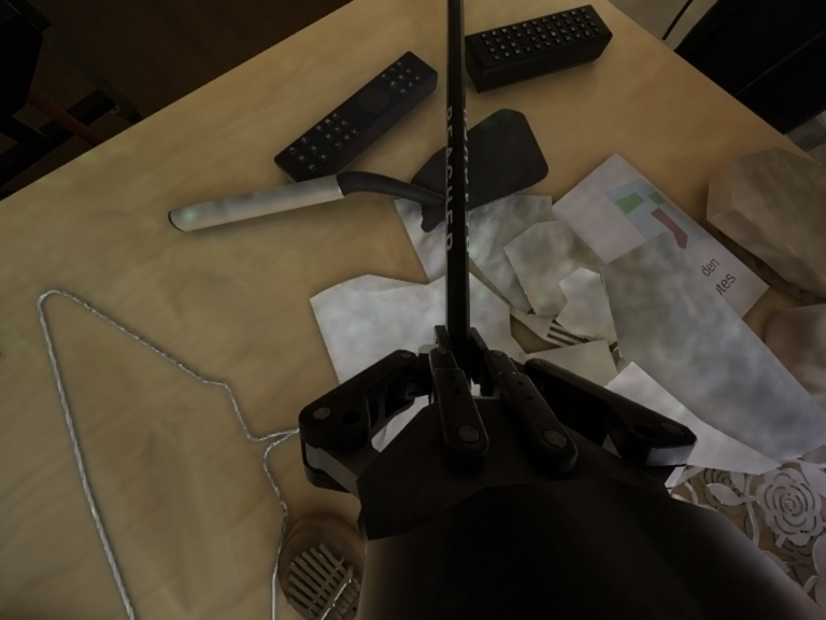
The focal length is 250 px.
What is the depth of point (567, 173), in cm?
27.0
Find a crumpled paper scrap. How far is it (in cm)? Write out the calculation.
Pixel: (559, 259)
Edges: (539, 222), (595, 341)
Size in pixels = sqrt((595 - 539)**2 + (341 - 222)**2) = 132 px
True size ~ 11.8 cm
Depth = focal length * true size / size in pixels = 250 * 11.8 / 132 = 22.3 cm
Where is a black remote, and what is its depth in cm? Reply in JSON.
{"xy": [340, 129], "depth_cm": 24.4}
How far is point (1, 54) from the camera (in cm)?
24.7
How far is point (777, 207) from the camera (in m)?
0.23
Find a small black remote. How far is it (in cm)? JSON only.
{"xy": [487, 57], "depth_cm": 26.4}
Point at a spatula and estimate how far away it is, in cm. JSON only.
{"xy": [212, 213], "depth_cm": 22.4}
